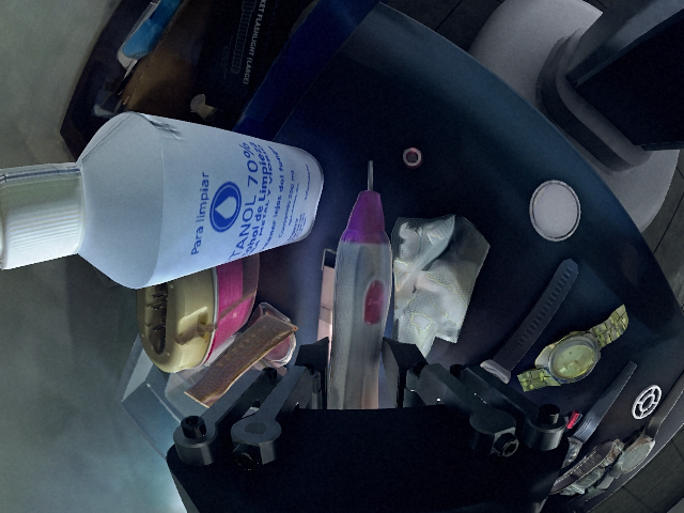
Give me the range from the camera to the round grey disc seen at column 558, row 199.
17.8 centimeters.
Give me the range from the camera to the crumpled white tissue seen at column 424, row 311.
20.2 centimeters.
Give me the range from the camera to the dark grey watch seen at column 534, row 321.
19.0 centimeters.
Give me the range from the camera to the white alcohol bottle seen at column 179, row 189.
8.9 centimeters.
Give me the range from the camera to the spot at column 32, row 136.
47.4 centimeters.
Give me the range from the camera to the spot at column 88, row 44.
45.6 centimeters.
